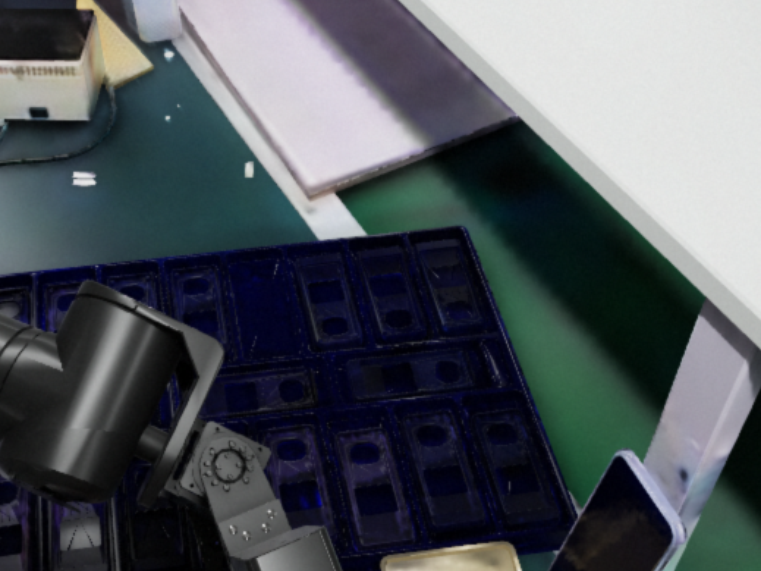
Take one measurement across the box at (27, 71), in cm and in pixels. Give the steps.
True size ≈ 11.7 cm
Opposite edges: (27, 8), (27, 118)
Size in the image = 118 - 8 = 110 px
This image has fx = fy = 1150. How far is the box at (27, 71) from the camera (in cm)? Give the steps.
Depth = focal length · true size / size in the image = 1150 · 11.7 / 110 = 122.3 cm
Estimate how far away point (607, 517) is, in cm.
76.3
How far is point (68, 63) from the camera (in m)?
1.159
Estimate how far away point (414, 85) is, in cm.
123.0
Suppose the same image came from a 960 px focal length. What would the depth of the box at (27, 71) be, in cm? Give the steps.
Depth = focal length · true size / size in the image = 960 · 11.7 / 110 = 102.1 cm
